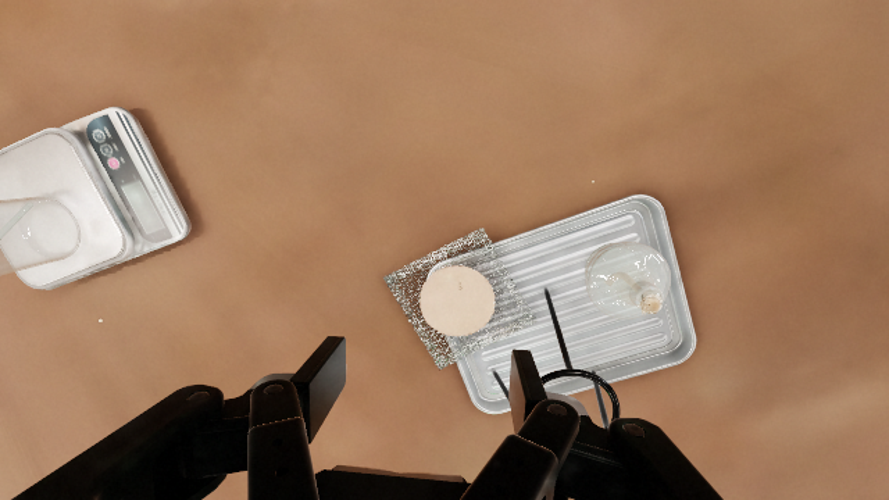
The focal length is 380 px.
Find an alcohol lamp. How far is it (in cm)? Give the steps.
Location: (641, 292)
Edges: (586, 280), (670, 280)
Apparent span = 670 - 586 = 84 px
True span ≈ 7.7 cm
Distance = focal length · true span / apparent span = 380 · 7.7 / 84 = 34.8 cm
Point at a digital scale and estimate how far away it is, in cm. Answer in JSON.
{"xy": [140, 218], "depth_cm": 41.4}
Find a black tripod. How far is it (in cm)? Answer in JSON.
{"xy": [617, 413], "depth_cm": 31.6}
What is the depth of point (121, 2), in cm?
38.7
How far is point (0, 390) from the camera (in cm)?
51.7
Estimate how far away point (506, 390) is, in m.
0.398
